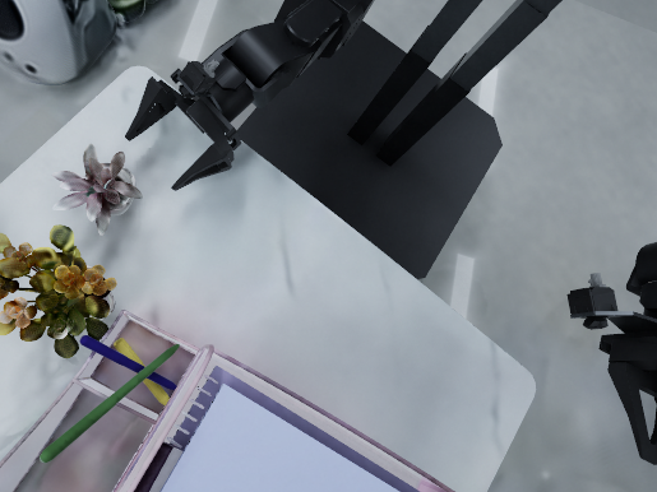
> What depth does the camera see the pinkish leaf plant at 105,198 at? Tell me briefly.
From the viewpoint of this photo, the pinkish leaf plant at 105,198 is 0.503 m away.
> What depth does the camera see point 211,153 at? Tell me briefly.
From the viewpoint of this photo, point 211,153 is 0.530 m away.
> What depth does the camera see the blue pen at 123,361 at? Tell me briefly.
From the viewpoint of this photo, the blue pen at 123,361 is 0.459 m away.
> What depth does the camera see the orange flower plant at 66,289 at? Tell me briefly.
From the viewpoint of this photo, the orange flower plant at 66,289 is 0.415 m away.
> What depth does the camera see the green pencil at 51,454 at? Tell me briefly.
From the viewpoint of this photo, the green pencil at 51,454 is 0.328 m away.
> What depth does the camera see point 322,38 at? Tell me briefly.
From the viewpoint of this photo, point 322,38 is 0.626 m away.
